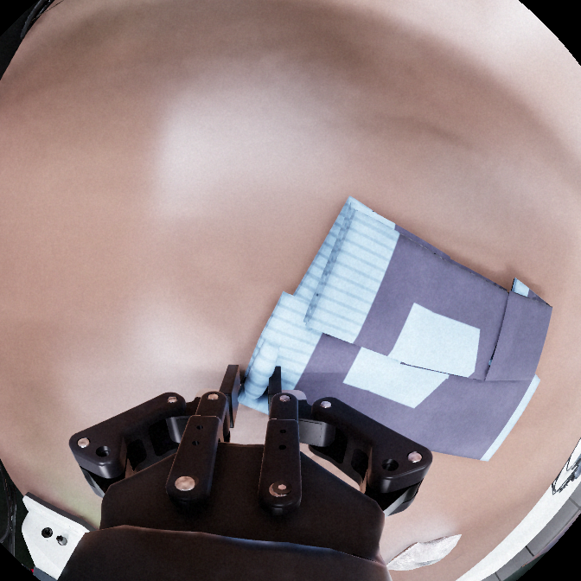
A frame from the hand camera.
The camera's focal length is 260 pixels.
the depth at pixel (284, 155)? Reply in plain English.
Seen from the camera, pixel (284, 155) lies at a depth of 5.8 inches.
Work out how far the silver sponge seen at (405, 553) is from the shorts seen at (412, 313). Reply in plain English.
The distance from the silver sponge seen at (405, 553) to the shorts seen at (412, 313) is 15.4 inches.
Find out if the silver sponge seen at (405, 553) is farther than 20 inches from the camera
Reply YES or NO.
NO
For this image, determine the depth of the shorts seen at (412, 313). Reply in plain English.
The camera sees the shorts seen at (412, 313) at a depth of 6.1 inches.
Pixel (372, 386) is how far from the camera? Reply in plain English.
The distance between the lens and pixel (372, 386) is 6.5 inches.
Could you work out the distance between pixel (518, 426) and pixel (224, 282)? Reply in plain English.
Measured in 3D, the distance from pixel (518, 426) to pixel (224, 282) is 14.9 inches.
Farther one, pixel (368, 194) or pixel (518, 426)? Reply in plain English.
Measured from the camera, the farther of pixel (368, 194) and pixel (518, 426) is pixel (518, 426).
